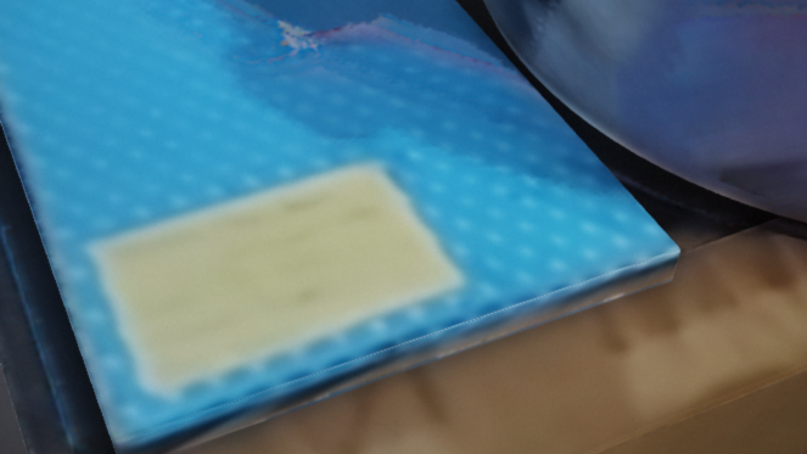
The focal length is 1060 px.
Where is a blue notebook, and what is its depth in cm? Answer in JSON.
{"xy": [222, 280], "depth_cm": 29.0}
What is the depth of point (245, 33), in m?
0.37
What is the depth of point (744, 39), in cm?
27.2
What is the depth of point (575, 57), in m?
0.33
